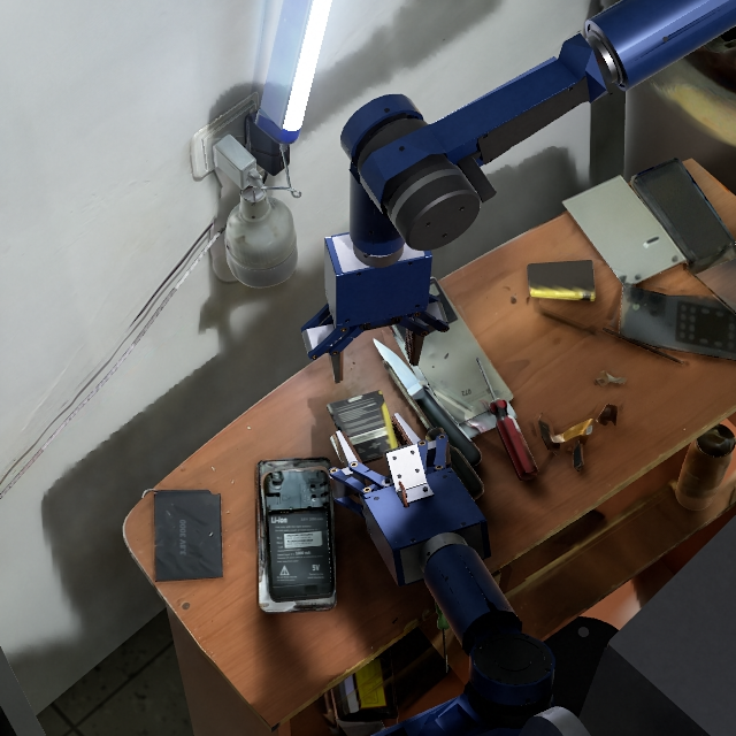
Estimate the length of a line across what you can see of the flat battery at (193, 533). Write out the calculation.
Actual span ≈ 6.1 cm
Endpoints: (154, 535), (221, 532)
Apparent span = sqrt((221 - 154)^2 + (535 - 532)^2) = 67 px
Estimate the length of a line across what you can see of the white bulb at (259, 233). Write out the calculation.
Actual span ≈ 7.0 cm
Endpoints: (225, 233), (295, 233)
Apparent span = 295 - 225 = 70 px
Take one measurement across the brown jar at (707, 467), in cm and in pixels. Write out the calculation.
Actual span ≈ 4.6 cm
Endpoints: (685, 458), (725, 474)
Apparent span = sqrt((725 - 685)^2 + (474 - 458)^2) = 43 px
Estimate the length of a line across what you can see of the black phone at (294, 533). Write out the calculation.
Actual span ≈ 5.9 cm
Endpoints: (265, 536), (332, 531)
Apparent span = sqrt((332 - 265)^2 + (536 - 531)^2) = 67 px
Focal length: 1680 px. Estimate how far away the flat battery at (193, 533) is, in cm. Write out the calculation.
Depth = focal length * actual span / apparent span = 1680 * 6.1 / 67 = 153.0 cm
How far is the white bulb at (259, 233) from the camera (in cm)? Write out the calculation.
Depth = focal length * actual span / apparent span = 1680 * 7.0 / 70 = 168.0 cm
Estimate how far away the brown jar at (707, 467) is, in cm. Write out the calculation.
Depth = focal length * actual span / apparent span = 1680 * 4.6 / 43 = 179.7 cm
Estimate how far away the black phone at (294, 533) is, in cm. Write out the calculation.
Depth = focal length * actual span / apparent span = 1680 * 5.9 / 67 = 147.9 cm
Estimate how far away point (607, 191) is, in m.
1.72
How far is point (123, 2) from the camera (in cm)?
139.7
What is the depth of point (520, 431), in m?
1.56
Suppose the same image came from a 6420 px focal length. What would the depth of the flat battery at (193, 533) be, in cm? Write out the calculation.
Depth = focal length * actual span / apparent span = 6420 * 6.1 / 67 = 584.5 cm
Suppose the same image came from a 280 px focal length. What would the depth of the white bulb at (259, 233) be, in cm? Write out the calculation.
Depth = focal length * actual span / apparent span = 280 * 7.0 / 70 = 28.0 cm
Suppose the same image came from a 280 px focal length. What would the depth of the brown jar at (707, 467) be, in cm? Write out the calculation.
Depth = focal length * actual span / apparent span = 280 * 4.6 / 43 = 30.0 cm
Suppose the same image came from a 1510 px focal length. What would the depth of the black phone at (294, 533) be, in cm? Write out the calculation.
Depth = focal length * actual span / apparent span = 1510 * 5.9 / 67 = 133.0 cm
